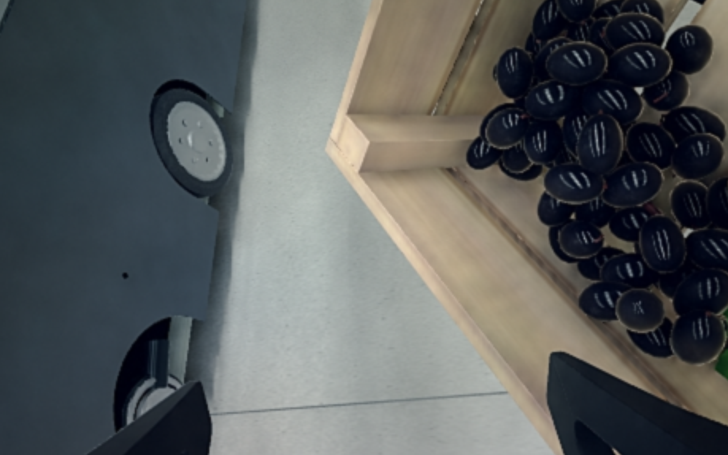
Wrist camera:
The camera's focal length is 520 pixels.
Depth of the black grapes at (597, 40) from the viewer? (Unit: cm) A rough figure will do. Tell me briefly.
25 centimetres from the camera.

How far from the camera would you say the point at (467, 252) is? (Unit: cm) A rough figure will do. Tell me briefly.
Roughly 25 centimetres.

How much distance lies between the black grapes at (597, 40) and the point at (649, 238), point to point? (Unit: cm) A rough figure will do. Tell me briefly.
Best guess: 10 centimetres.

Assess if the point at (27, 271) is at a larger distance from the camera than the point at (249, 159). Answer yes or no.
No.

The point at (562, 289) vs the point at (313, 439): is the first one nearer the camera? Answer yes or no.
Yes.

